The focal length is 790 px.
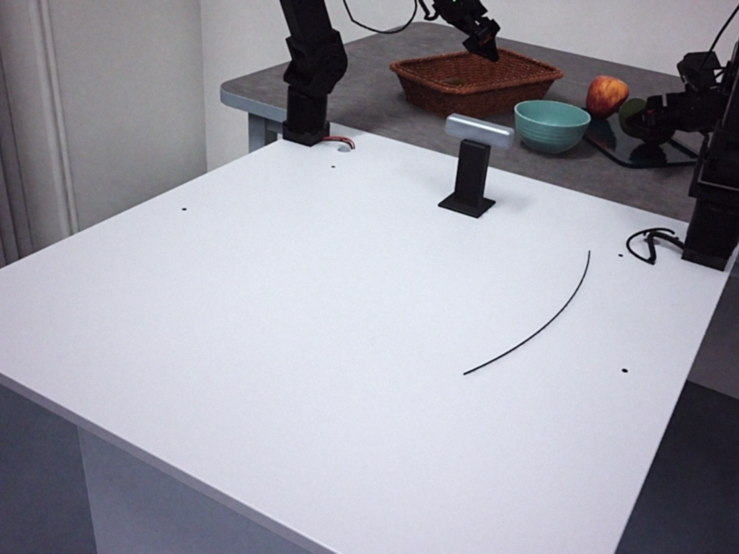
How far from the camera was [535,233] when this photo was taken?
3.298 feet

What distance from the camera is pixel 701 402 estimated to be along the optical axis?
194.4 cm

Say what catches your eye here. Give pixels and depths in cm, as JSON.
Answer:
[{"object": "green bowl", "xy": [557, 129], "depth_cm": 121.2}]

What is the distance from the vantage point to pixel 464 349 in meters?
0.777

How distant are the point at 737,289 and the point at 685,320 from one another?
1137 mm

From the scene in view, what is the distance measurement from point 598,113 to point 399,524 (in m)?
1.029

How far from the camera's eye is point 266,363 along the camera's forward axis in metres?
0.737

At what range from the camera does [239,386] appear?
2.316ft

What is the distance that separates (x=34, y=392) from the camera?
2.251ft

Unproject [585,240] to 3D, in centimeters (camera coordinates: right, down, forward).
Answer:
(27.3, -4.6, 99.7)

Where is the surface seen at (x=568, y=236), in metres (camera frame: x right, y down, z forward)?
(0.254, -0.052, 1.003)

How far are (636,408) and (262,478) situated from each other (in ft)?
1.123

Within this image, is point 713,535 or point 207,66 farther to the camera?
point 207,66

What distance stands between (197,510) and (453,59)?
103.1 cm

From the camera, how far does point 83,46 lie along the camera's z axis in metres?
2.096

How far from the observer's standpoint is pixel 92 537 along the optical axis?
148.3 cm

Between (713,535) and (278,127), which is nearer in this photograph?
(278,127)
